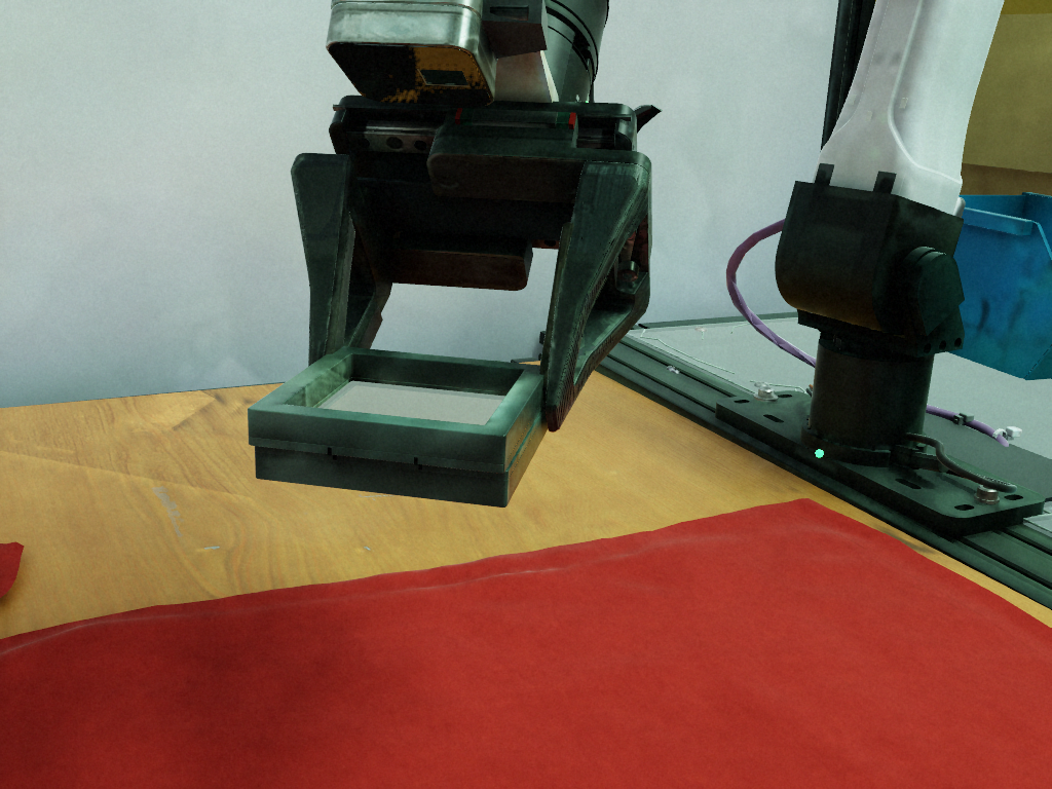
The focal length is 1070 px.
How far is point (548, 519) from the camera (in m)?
0.529
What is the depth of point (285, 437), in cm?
27.7
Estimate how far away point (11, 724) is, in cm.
34.5
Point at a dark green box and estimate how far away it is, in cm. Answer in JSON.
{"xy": [366, 433], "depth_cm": 27.3}
